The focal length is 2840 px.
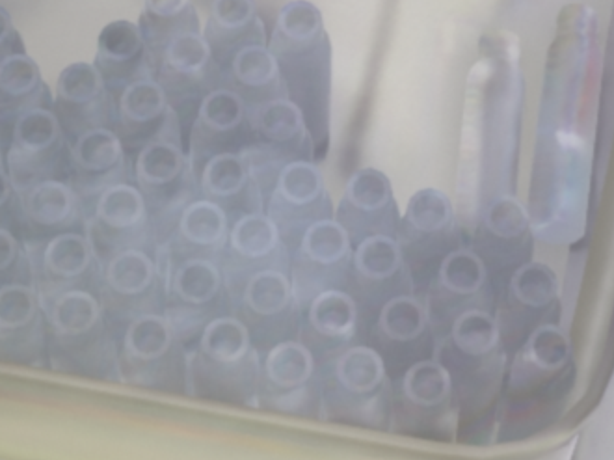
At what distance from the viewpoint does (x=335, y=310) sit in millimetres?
655

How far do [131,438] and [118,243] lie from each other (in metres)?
0.04

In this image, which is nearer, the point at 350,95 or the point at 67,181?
the point at 67,181

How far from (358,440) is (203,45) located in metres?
0.11

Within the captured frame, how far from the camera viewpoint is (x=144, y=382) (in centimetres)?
64.9

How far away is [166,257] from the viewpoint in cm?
69.1

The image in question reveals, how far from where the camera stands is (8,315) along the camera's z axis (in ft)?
2.15

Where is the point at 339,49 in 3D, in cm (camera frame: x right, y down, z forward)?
(0.9, -4.8, 75.7)

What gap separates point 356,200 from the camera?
26.04 inches

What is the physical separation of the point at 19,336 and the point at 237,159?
0.07 meters

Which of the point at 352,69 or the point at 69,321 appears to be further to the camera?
the point at 352,69

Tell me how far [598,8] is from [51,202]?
176 millimetres

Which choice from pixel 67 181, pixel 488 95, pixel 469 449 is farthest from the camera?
pixel 488 95

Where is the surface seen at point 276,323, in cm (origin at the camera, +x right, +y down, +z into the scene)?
(-0.7, 2.1, 65.1)

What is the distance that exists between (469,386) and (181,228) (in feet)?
0.25

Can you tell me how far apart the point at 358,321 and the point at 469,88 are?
109 mm

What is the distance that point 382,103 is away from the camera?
749mm

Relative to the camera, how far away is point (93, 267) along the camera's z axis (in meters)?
0.66

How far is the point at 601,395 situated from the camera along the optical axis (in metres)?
0.63

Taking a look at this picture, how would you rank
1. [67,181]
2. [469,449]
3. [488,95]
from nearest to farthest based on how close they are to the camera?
[469,449]
[67,181]
[488,95]

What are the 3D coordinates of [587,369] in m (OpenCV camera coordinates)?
(0.066, 0.033, 0.665)

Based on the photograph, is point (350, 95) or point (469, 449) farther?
point (350, 95)

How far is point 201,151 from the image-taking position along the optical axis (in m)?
0.68
